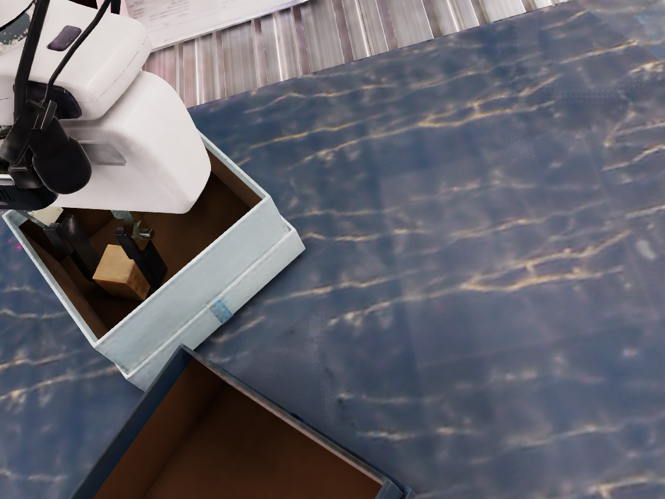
the light blue box at <288, 253> depth value: 0.480 metres.
closer one (the spot at pixel <515, 78>, the spot at pixel <383, 340>): The spot at pixel <383, 340>.
the spot at pixel <608, 158> camera distance: 0.474 metres.
closer to viewer the spot at pixel <406, 169> vs the spot at pixel <201, 391>: The spot at pixel <201, 391>.
nearest to cam (the spot at pixel <430, 8>|the spot at pixel <474, 303>): The spot at pixel <474, 303>.
estimated 3D distance, the spot at pixel <608, 158> to the spot at pixel <406, 169>: 0.145 metres.
